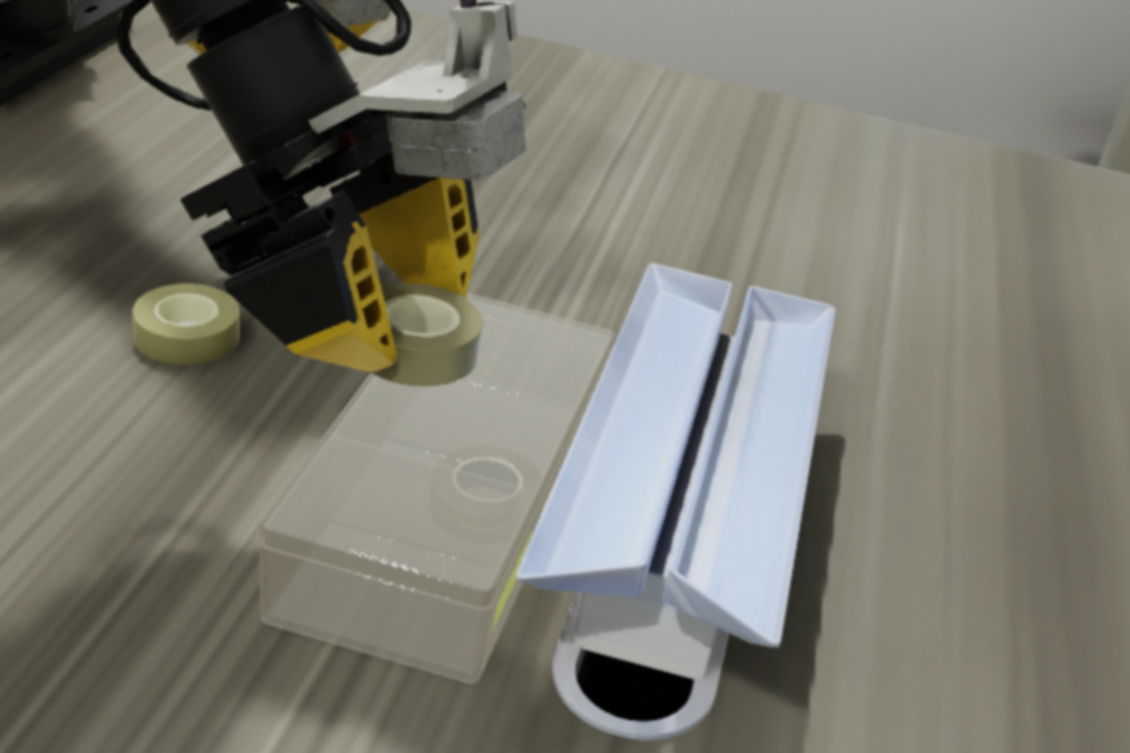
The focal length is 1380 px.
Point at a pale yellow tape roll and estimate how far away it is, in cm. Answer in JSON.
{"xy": [187, 316], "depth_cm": 75.7}
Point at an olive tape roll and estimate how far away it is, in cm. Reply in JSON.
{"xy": [442, 357], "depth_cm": 57.5}
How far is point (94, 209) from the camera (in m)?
0.85
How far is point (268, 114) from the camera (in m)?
0.54
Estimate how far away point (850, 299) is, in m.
0.90
